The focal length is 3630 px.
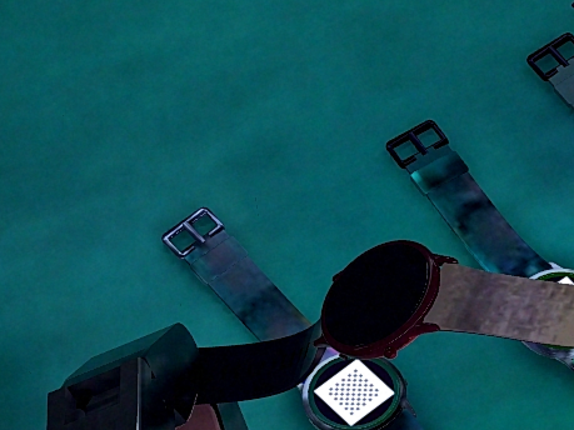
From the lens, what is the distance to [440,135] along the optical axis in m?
1.600

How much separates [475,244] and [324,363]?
0.297 ft

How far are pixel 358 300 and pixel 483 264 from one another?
0.410 meters

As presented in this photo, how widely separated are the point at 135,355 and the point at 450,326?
11.5 centimetres

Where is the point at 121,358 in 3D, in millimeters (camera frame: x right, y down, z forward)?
(-54, 47, 1197)

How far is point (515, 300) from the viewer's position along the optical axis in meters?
1.139

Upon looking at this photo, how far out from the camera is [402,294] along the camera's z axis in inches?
45.27

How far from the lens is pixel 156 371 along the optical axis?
1.192m

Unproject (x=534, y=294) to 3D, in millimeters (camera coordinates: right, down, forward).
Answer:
(78, 25, 1139)

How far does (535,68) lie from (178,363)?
444 millimetres

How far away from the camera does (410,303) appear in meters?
1.145

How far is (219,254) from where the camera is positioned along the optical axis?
61.61 inches

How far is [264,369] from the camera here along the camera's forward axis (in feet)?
3.997

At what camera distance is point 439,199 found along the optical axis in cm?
158.4

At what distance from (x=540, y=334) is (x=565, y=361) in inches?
16.03

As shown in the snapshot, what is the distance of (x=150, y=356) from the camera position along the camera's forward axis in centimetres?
119.1

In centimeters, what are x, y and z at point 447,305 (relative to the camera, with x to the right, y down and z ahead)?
(5.0, 2.9, 114.3)

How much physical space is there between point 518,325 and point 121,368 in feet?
0.442
